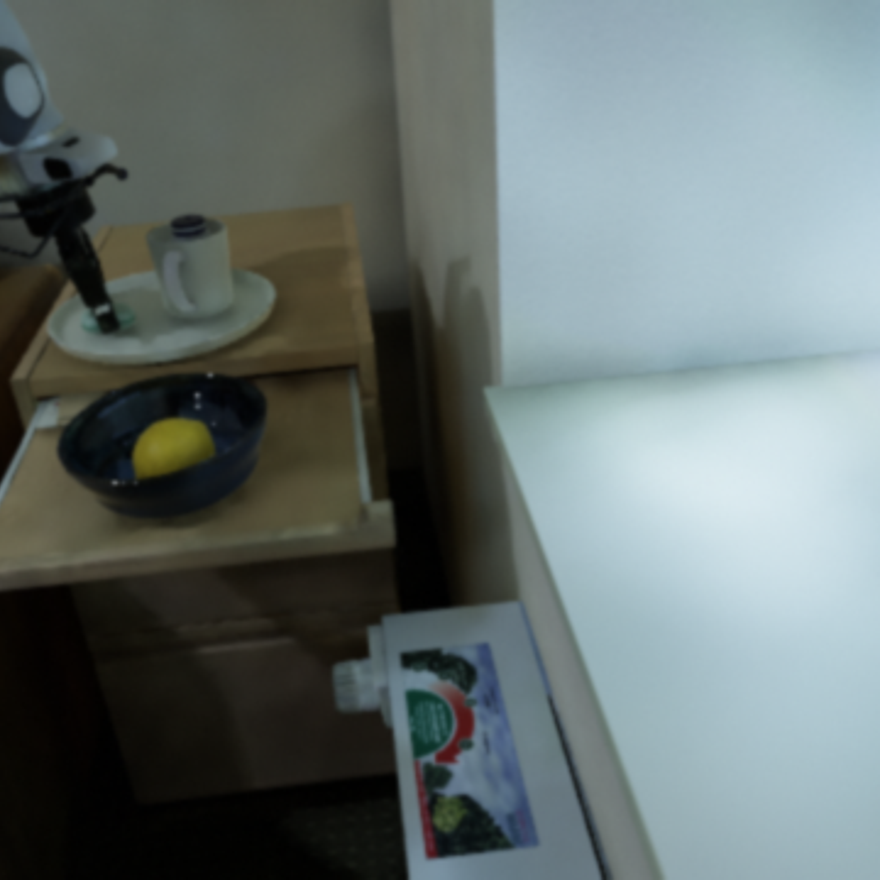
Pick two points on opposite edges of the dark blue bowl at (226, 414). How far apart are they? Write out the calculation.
Actual size ≈ 17.0 cm
Opposite edges: (68, 471), (266, 422)
Size in the image = √((266 - 68)² + (471 - 422)²) = 204 px
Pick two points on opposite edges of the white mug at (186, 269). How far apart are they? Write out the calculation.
Actual size ≈ 8.2 cm
Opposite edges: (156, 272), (229, 265)
Size in the image = √((229 - 156)² + (272 - 265)²) = 73 px
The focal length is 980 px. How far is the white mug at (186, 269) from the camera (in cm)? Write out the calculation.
Distance from the camera = focal length · actual size / size in the image = 980 · 8.2 / 73 = 110.1 cm
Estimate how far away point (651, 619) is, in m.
0.580
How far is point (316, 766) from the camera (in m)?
1.349
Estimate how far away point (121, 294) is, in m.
1.234
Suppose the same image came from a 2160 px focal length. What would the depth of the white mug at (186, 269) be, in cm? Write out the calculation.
Distance from the camera = focal length · actual size / size in the image = 2160 · 8.2 / 73 = 242.6 cm
